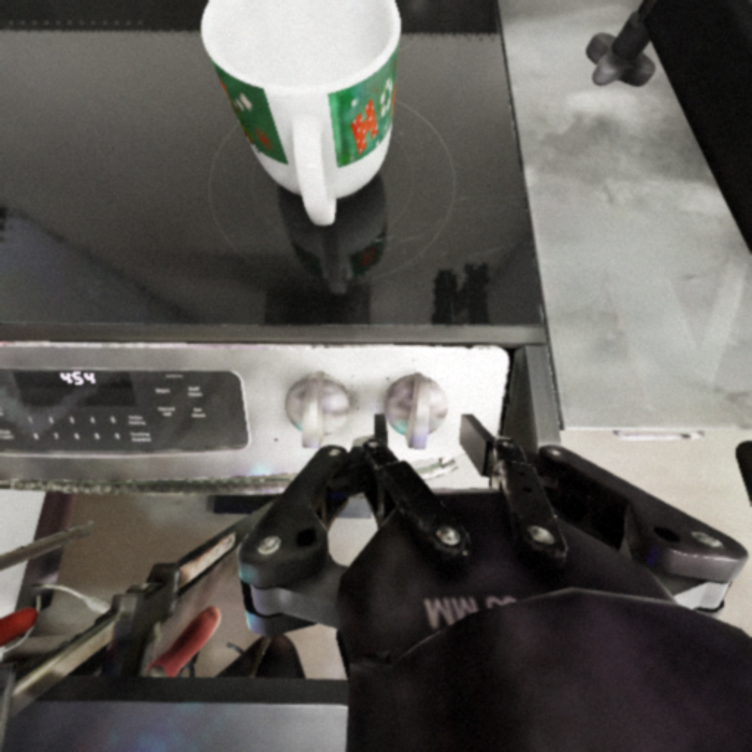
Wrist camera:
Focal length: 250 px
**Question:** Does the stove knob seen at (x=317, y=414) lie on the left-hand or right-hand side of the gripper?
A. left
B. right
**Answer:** A

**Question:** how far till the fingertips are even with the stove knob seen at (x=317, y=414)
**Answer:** 0.010 metres

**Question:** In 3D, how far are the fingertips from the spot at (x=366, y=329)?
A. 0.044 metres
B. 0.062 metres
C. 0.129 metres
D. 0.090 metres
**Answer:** D

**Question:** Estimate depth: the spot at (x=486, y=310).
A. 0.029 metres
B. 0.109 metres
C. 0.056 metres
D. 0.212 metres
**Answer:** D

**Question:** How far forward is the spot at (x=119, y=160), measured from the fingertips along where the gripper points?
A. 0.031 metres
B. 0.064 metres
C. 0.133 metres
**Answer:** C

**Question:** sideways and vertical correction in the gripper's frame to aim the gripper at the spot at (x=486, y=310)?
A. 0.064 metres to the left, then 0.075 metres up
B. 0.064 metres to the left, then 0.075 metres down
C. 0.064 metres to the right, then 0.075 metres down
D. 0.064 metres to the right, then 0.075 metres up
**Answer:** D

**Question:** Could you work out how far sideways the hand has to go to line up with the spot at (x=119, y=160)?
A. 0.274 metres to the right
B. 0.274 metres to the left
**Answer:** B

